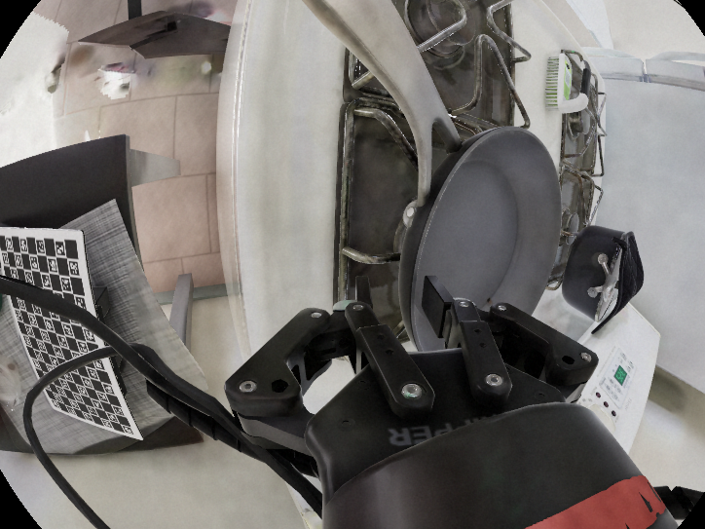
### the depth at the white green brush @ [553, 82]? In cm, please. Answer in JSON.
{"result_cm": 28}

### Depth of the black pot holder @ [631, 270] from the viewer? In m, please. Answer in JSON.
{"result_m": 0.29}

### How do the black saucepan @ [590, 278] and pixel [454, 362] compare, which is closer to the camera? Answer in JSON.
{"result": "pixel [454, 362]"}

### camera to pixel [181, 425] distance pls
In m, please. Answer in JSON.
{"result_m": 0.37}

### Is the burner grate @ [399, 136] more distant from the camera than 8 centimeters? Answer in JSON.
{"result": true}

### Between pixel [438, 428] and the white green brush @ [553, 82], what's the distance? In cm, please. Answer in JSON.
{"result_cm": 46}

